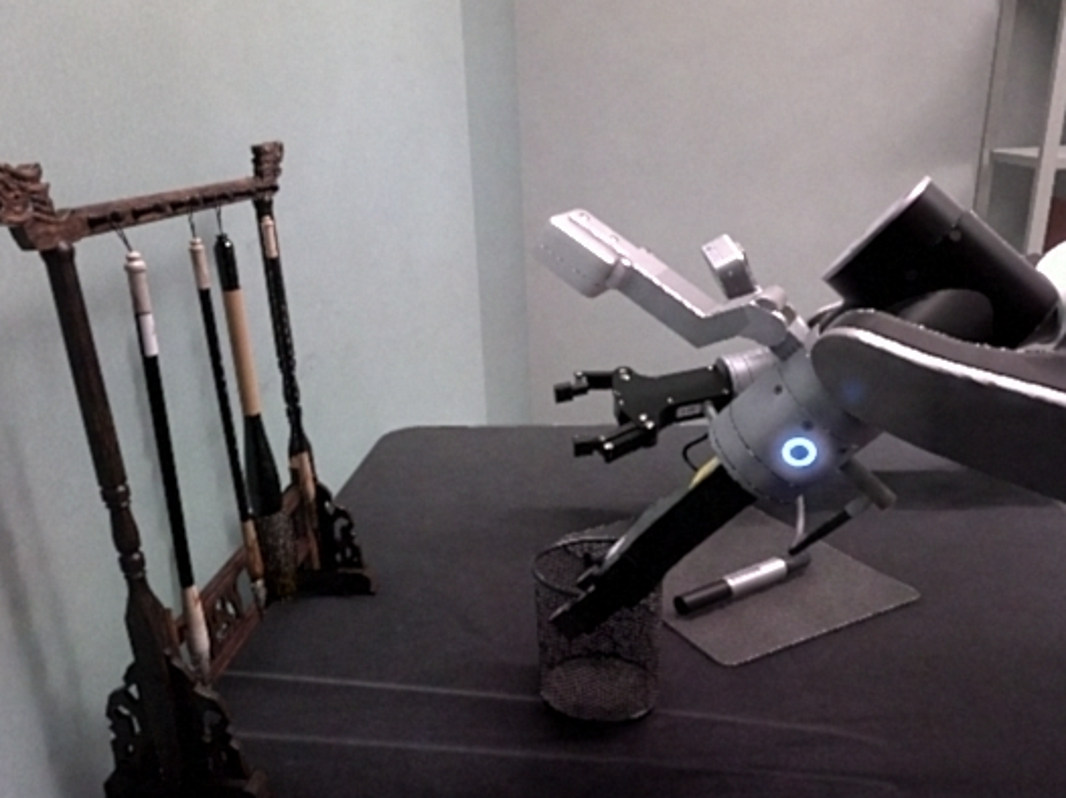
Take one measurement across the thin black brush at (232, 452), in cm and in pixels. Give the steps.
Real size ≈ 26.7 cm
Endpoints: (189, 217), (263, 618)
Size in pixels = √((263 - 189)² + (618 - 217)²) = 408 px
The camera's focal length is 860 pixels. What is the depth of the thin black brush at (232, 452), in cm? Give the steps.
Depth = focal length × real size / size in pixels = 860 × 26.7 / 408 = 56.3 cm
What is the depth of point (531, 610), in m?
0.695
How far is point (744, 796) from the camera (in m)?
0.489
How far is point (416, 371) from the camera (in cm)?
133.0
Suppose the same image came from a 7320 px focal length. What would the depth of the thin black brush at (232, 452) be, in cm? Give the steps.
Depth = focal length × real size / size in pixels = 7320 × 26.7 / 408 = 479.0 cm
